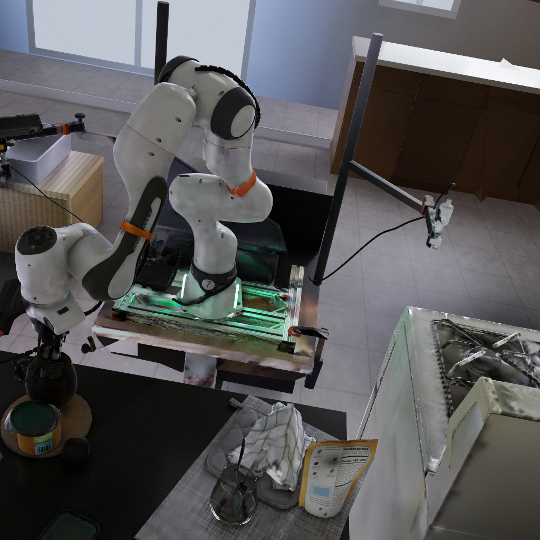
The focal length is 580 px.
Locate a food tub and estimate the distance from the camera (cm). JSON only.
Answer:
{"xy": [49, 439], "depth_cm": 117.3}

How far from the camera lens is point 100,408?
1319 millimetres

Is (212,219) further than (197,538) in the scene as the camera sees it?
Yes

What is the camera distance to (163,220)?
5.861 feet

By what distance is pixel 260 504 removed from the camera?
3.861ft

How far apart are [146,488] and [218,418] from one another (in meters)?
0.24

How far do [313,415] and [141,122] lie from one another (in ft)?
2.57

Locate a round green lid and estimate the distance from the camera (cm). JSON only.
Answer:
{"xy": [27, 420], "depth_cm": 116.5}

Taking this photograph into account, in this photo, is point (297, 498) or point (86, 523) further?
point (297, 498)

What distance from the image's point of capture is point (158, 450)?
125.0 cm

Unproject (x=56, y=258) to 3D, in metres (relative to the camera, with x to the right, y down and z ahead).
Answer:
(-0.388, -0.021, 1.057)

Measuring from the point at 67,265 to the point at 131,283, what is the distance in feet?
0.41

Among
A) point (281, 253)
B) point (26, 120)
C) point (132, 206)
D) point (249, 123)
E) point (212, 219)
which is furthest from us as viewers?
point (281, 253)

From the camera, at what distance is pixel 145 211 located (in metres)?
1.07

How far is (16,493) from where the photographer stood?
1117 millimetres

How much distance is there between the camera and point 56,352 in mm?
1248

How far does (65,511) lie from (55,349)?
1.082ft

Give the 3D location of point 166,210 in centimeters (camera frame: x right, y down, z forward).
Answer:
(-32.8, -18.9, 184.0)

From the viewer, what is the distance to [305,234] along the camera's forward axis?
1999 mm
